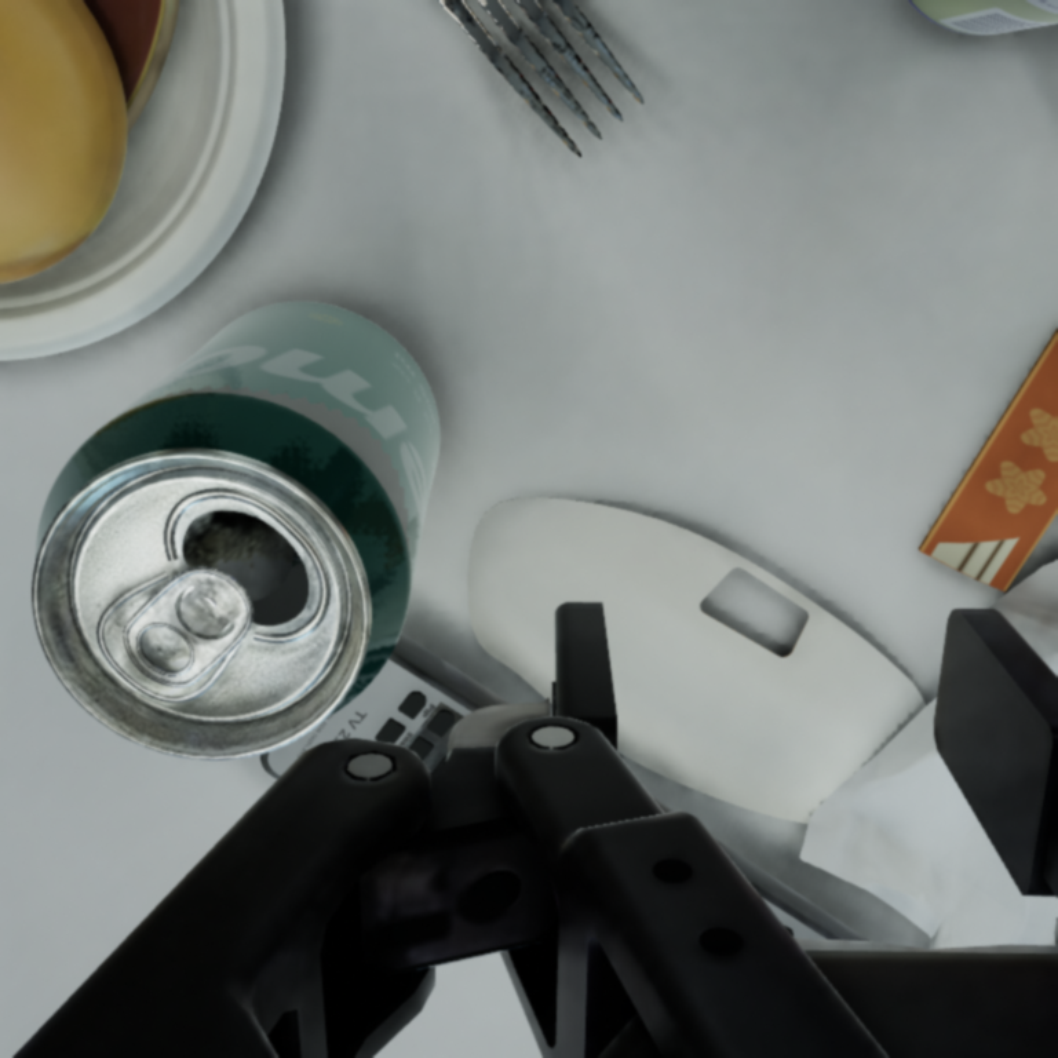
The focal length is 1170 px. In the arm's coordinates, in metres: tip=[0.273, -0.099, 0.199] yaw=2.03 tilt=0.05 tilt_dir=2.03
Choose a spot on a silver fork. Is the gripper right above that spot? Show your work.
Silver fork: at (478, 36)
Going straight down, the gripper lands at: (649, 422)
Gap right in the image ≈ -0.043 m
Gap up in the image ≈ 0.093 m
Image right, in the arm's axes = (cos(yaw), sin(yaw)) = (cos(2.03), sin(2.03)) = (-0.443, 0.896)
Image up, in the arm's axes = (-sin(yaw), cos(yaw)) = (-0.896, -0.443)
Move = gap right × image right + gap up × image up = -0.043 × (-0.443, 0.896) + 0.093 × (-0.896, -0.443) = (-0.064, -0.080) m
New position = tip + move = (0.273, -0.099) + (-0.064, -0.080) = (0.209, -0.179) m
Length of the move = √((-0.064)² + (-0.080)²) = 0.102 m
Lined up (within 0.02 m)? 0.102 ≥ 0.02, so no
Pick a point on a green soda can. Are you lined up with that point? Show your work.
Green soda can: at (250, 586)
Going straight down, the gripper lands at: (649, 422)
Gap right in the image ≈ -0.081 m
Gap up in the image ≈ -0.001 m
Image right, in the arm's axes = (cos(yaw), sin(yaw)) = (cos(2.03), sin(2.03)) = (-0.443, 0.896)
Image up, in the arm's axes = (-sin(yaw), cos(yaw)) = (-0.896, -0.443)
Move = gap right × image right + gap up × image up = -0.081 × (-0.443, 0.896) + (-0.001) × (-0.896, -0.443) = (0.037, -0.072) m
New position = tip + move = (0.273, -0.099) + (0.037, -0.072) = (0.310, -0.171) m
Length of the move = √(0.037² + (-0.072)²) = 0.081 m
Lined up (within 0.02 m)? 0.081 ≥ 0.02, so no
